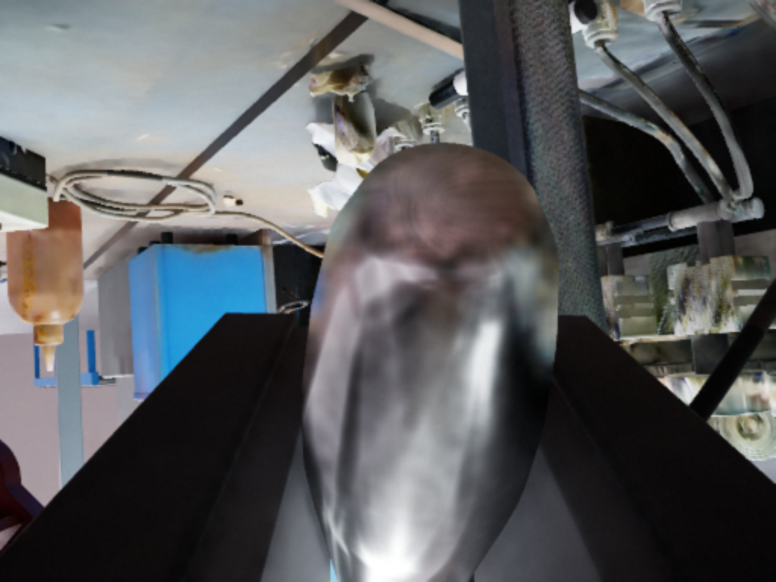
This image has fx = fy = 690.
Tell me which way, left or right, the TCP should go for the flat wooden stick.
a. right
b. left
a
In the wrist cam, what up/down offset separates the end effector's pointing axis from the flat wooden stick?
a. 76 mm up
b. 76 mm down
a
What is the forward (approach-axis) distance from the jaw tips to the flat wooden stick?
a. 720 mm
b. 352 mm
b
